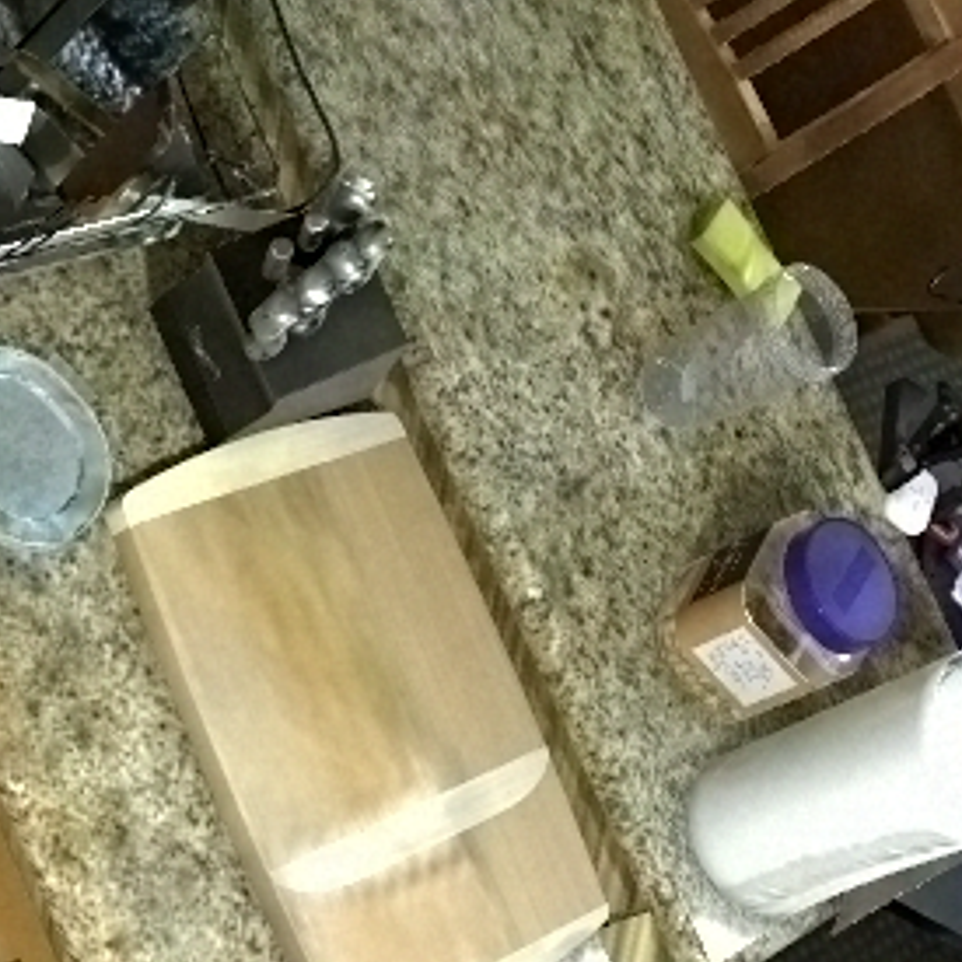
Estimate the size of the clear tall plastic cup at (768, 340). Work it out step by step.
Physical size ≈ 19.6 cm
Opposite edges: (647, 402), (846, 302)
Size in pixels = sqrt((846 - 647)^2 + (402 - 302)^2) = 223 px
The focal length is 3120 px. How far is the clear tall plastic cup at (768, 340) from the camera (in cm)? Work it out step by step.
Depth = focal length * physical size / size in pixels = 3120 * 19.6 / 223 = 274.2 cm
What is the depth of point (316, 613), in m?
2.51
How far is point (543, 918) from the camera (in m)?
2.55
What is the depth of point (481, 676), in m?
2.61
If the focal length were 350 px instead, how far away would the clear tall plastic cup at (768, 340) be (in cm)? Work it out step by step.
Depth = focal length * physical size / size in pixels = 350 * 19.6 / 223 = 30.8 cm
